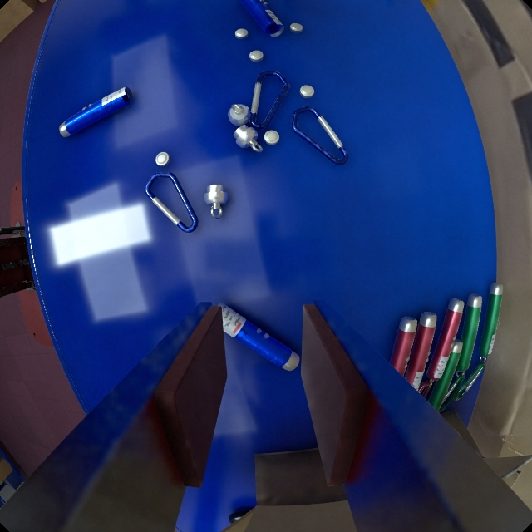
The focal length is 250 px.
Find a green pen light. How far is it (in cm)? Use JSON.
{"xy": [473, 305], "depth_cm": 14.7}
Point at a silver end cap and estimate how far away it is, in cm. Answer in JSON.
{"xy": [212, 195], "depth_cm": 13.3}
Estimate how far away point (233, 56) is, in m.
0.131
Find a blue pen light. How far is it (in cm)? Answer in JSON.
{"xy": [233, 327], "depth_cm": 14.3}
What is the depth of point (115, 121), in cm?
13.6
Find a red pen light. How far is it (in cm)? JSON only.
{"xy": [451, 332], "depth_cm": 14.7}
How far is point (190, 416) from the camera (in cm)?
3.4
